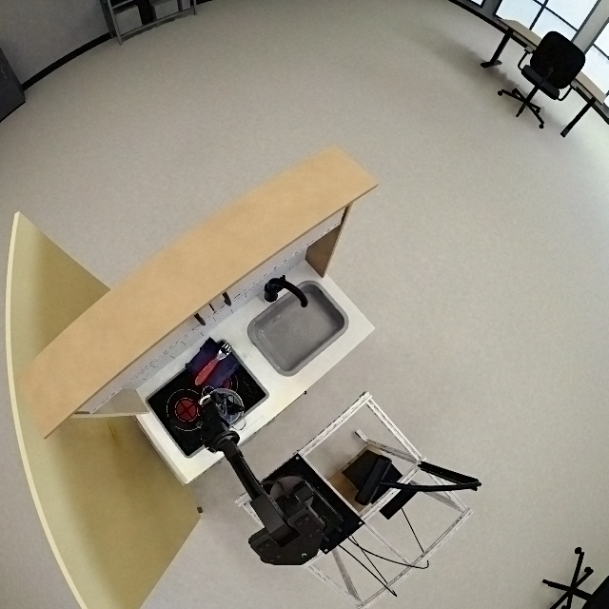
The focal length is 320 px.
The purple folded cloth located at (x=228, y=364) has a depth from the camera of 76.8 cm.
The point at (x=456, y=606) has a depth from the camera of 109.4 cm.
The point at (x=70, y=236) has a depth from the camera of 156.7 cm.
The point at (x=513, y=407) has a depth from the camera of 149.6 cm.
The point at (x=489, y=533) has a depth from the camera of 125.7 cm.
